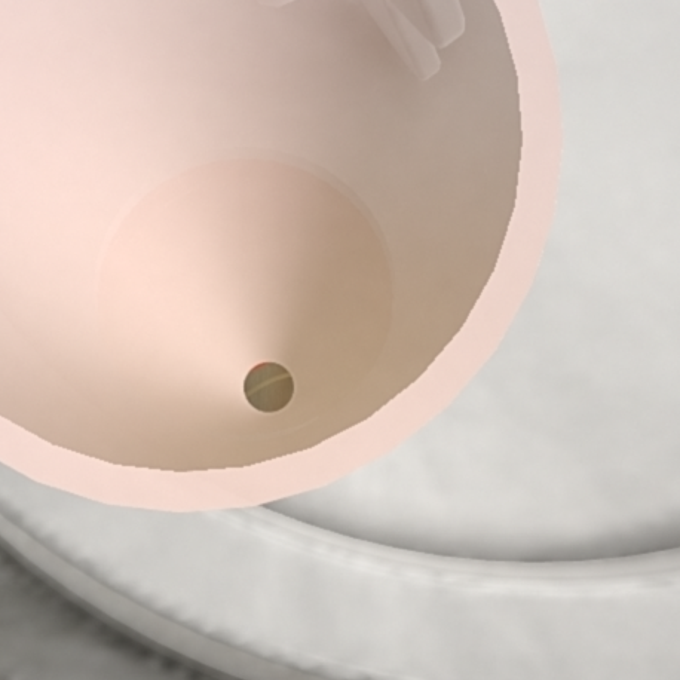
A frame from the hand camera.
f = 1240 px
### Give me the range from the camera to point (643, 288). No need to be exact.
0.06 m

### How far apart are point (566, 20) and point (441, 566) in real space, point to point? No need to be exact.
0.03 m

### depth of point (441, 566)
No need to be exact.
0.05 m

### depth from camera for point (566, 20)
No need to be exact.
0.06 m

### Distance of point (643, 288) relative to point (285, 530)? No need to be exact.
0.02 m

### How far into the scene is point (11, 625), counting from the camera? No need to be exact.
0.06 m

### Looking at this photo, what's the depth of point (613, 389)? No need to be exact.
0.06 m

